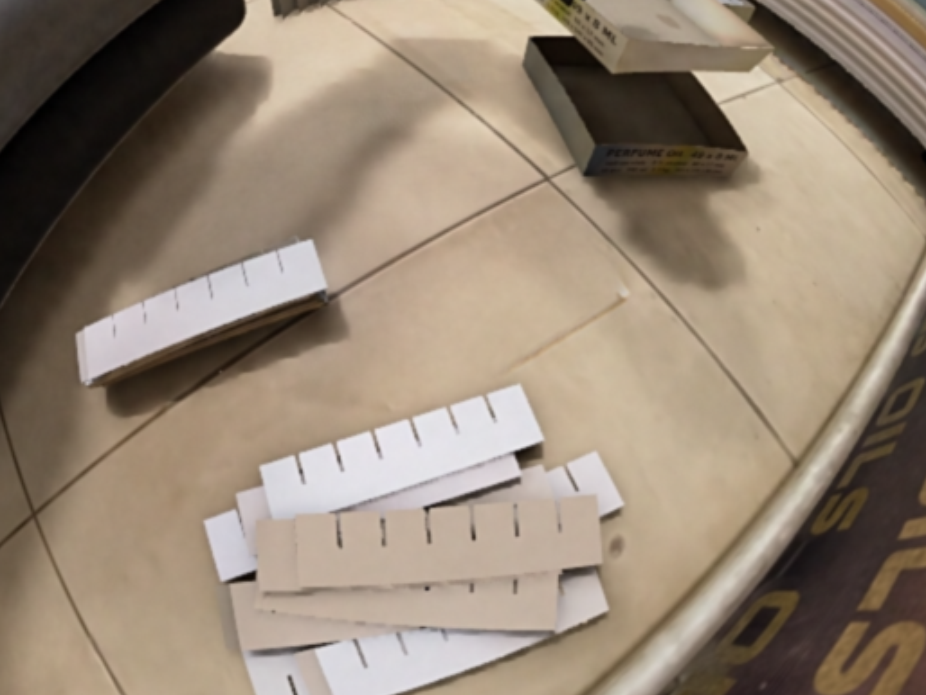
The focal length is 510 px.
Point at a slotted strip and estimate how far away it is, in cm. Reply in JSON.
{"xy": [312, 544], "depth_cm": 22.1}
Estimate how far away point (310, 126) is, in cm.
33.6
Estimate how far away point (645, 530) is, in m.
0.26
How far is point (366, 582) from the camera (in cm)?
22.0
